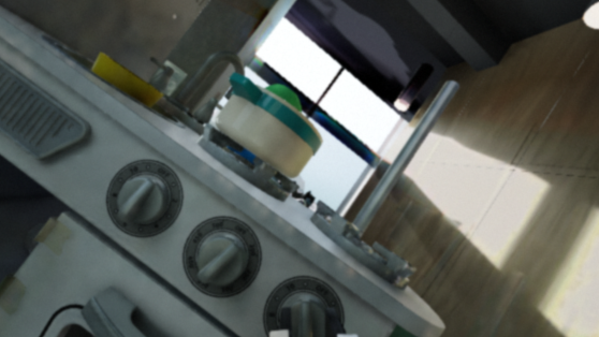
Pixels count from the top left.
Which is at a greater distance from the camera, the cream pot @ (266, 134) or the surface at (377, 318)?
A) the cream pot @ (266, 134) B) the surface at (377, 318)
A
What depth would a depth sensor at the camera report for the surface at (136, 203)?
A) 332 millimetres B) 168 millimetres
B
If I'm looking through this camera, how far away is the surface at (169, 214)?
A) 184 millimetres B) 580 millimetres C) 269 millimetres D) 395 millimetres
A
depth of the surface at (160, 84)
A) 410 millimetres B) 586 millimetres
A
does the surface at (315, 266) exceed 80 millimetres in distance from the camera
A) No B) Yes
B
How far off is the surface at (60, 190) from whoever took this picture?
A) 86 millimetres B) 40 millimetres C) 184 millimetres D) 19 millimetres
C
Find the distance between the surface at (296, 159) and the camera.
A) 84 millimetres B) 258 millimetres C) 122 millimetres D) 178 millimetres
B
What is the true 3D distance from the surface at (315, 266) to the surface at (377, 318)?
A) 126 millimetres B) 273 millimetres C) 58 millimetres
C
